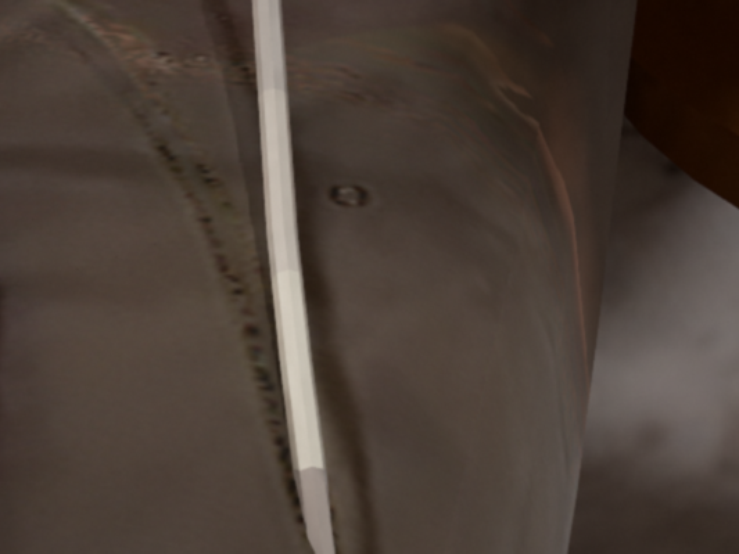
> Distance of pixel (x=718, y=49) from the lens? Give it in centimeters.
Roughly 92.7 cm.
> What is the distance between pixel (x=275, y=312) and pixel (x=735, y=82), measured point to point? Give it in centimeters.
Roughly 58.0 cm.
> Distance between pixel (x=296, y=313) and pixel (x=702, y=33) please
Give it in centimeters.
Roughly 61.7 cm.
